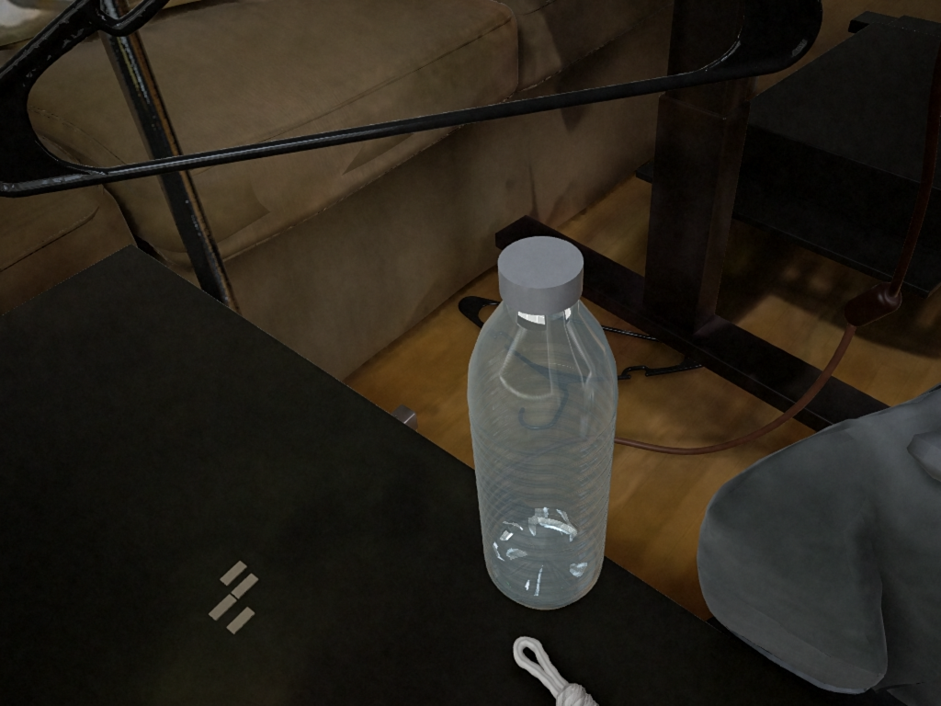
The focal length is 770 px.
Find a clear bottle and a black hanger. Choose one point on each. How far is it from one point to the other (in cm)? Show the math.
Clear bottle: pixel (554, 391), depth ≈ 27.8 cm
Black hanger: pixel (783, 33), depth ≈ 36.3 cm
Offset across the image ≈ 20.1 cm
Depth offset = 36.3 − 27.8 = 8.5 cm
Total distance = √(offset across the image² + depth offset²) = √(20.1² + 8.5²) = 21.8 cm
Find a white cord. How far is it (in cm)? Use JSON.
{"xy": [557, 682], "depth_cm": 35.1}
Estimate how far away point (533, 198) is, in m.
1.29
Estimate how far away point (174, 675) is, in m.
0.38
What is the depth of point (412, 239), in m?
1.10
